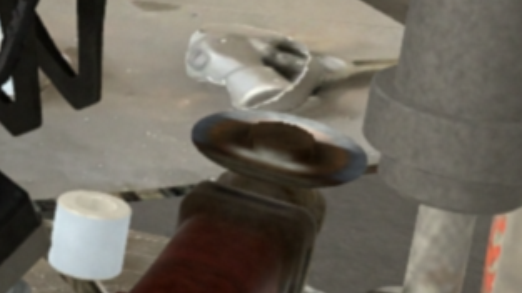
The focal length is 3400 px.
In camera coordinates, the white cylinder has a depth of 1.6 meters.
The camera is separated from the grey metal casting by 2.4 meters.
